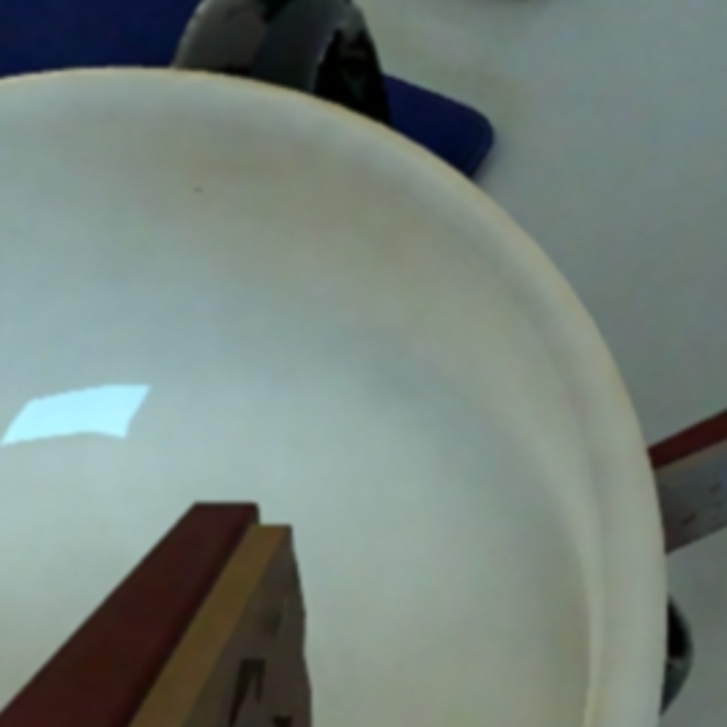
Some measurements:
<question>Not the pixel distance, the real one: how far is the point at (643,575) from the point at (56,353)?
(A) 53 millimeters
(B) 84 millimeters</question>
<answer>(B)</answer>
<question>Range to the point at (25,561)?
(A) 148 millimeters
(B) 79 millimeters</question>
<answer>(A)</answer>
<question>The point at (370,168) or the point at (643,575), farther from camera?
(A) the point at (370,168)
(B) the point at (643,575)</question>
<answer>(A)</answer>
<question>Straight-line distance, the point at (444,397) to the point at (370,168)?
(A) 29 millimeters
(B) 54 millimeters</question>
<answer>(A)</answer>
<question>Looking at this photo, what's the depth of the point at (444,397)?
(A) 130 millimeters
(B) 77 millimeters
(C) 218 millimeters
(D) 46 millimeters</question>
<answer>(A)</answer>
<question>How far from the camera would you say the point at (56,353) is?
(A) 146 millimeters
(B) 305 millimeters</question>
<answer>(A)</answer>
